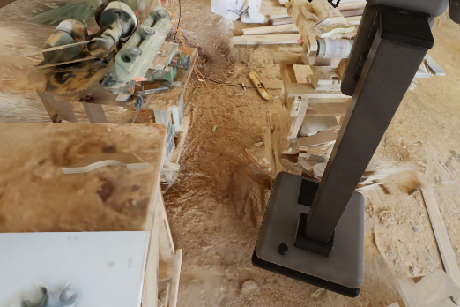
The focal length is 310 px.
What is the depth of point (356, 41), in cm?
84.5
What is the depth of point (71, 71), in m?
1.309
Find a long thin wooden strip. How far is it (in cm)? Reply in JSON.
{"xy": [435, 212], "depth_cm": 176.8}
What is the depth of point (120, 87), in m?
1.158
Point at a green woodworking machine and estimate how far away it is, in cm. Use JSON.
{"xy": [121, 78], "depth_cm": 112.8}
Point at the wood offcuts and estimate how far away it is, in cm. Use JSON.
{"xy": [285, 158], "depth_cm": 154.9}
